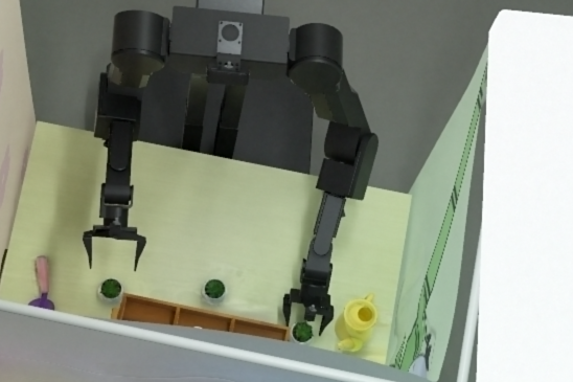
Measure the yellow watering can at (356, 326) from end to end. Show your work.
Physical size ~ 13.3 cm
Endpoints: (356, 299), (356, 350)
Apparent size = 350 - 299 = 51 px
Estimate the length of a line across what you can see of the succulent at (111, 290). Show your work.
Physical size ~ 6.6 cm
Endpoints: (111, 278), (111, 304)
Apparent size = 304 - 278 = 26 px
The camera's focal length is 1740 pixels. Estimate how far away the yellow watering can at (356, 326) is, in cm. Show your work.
Depth = focal length * physical size / apparent size = 1740 * 13.3 / 51 = 453.8 cm
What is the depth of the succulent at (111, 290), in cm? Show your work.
Depth = focal length * physical size / apparent size = 1740 * 6.6 / 26 = 441.7 cm
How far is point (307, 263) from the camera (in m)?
4.250
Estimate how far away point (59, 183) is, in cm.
441.3
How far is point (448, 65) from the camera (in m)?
5.403
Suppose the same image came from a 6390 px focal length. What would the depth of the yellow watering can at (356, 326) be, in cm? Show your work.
Depth = focal length * physical size / apparent size = 6390 * 13.3 / 51 = 1666.4 cm
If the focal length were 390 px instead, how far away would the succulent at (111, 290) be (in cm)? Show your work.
Depth = focal length * physical size / apparent size = 390 * 6.6 / 26 = 99.0 cm
